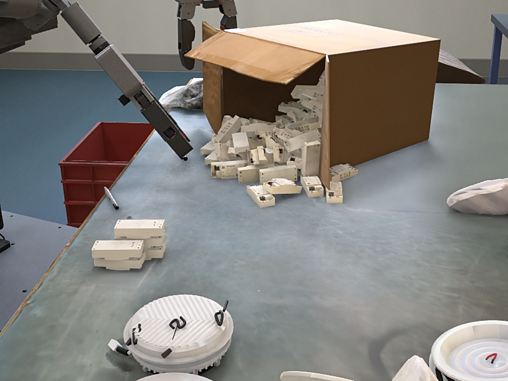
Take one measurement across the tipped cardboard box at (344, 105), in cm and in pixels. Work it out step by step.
True size ≈ 64.9 cm
Endpoints: (203, 88), (431, 116)
Apparent size = √((431 − 203)² + (116 − 88)²) = 230 px
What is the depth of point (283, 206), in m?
1.643
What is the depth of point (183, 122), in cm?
217.5
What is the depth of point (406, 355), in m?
1.146
